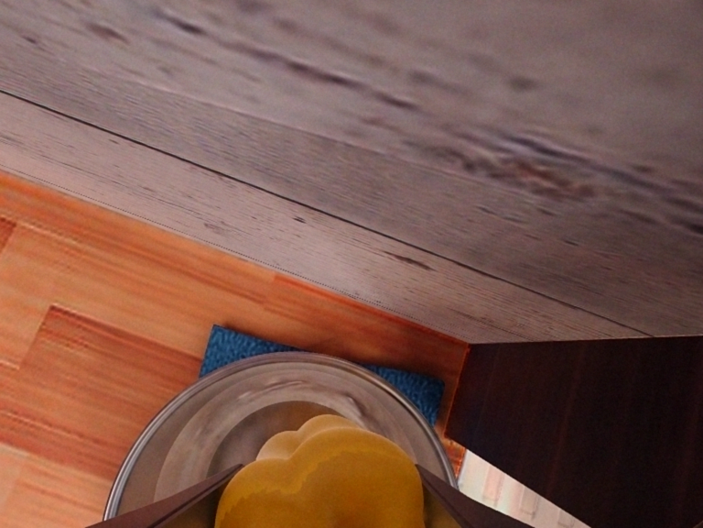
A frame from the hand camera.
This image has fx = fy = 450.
Pixel (621, 286) — depth?
A: 8.1 cm B: 4.5 cm
A

Where along the depth axis is pixel (371, 519), counting from the camera?
A: 9.2 cm B: 5.5 cm
A

Find the distance between pixel (513, 276) and pixel (621, 286). Measure in cm.
2.1 cm

I'm trying to figure out if pixel (362, 177) or pixel (348, 246) is closer to the camera. Which?
A: pixel (362, 177) B: pixel (348, 246)
A

What depth would a depth sensor at the camera report for pixel (376, 387)?
A: 72.8 cm B: 16.2 cm C: 34.4 cm D: 7.6 cm
B

Tell me the distance from the viewpoint to pixel (513, 276).
A: 4.4 cm B: 21.4 cm C: 47.0 cm D: 9.7 cm
D

